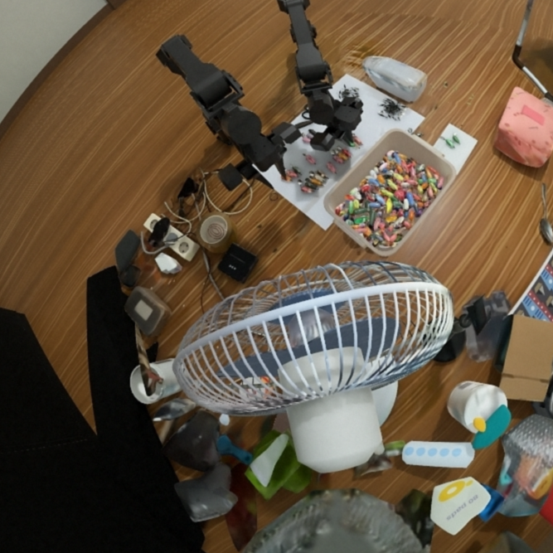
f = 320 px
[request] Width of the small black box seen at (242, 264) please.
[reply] 9 centimetres
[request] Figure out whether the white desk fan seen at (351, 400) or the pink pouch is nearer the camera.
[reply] Closer: the white desk fan
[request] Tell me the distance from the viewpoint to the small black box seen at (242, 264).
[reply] Maybe 83 centimetres.
